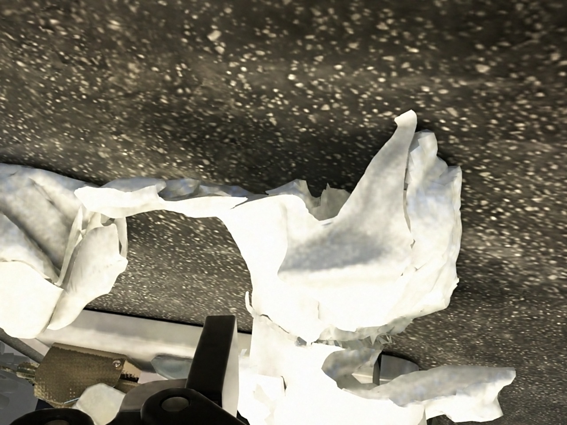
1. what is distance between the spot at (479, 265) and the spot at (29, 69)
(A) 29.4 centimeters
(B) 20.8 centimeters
B
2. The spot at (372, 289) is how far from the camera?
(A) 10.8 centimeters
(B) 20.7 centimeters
B
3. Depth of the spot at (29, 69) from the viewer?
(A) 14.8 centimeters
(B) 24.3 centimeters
B
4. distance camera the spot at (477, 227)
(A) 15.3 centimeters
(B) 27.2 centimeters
B
